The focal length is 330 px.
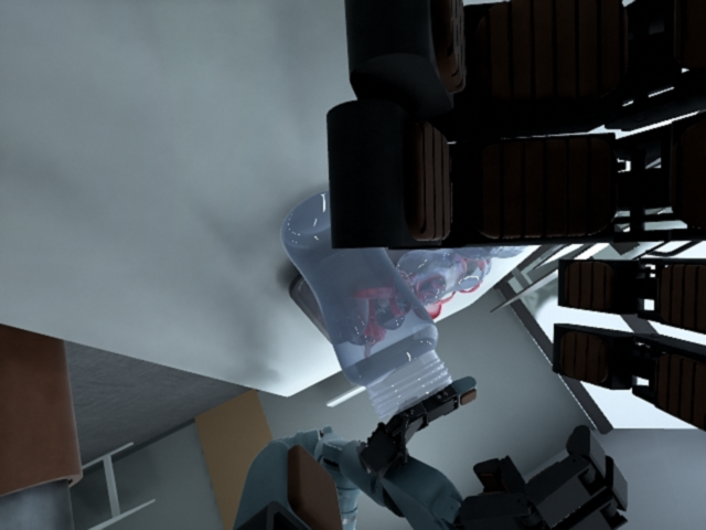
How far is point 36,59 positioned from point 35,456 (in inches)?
11.71

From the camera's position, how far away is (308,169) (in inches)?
7.90

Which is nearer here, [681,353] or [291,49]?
[681,353]

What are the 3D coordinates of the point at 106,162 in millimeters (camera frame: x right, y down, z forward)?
(-105, -44, 139)

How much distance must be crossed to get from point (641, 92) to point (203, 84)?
0.139 meters

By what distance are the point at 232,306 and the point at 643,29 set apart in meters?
0.319

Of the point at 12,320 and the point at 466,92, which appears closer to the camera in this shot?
the point at 466,92

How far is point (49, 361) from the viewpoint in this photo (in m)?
0.299

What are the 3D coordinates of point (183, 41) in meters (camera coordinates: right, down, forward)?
(-0.060, -0.079, 0.115)

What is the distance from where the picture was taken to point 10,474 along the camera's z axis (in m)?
0.234

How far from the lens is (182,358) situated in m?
0.374

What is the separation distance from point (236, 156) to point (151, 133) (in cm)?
3.9

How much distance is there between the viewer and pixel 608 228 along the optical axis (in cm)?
6.1

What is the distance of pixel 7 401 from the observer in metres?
0.254

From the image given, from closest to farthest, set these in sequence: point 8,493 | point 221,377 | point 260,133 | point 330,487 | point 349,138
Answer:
1. point 349,138
2. point 330,487
3. point 260,133
4. point 8,493
5. point 221,377

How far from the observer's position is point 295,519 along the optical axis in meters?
0.071

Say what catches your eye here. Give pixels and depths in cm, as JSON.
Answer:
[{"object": "clear plastic baby bottle", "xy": [370, 342], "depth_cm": 18.1}]

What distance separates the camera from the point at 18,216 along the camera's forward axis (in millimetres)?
142
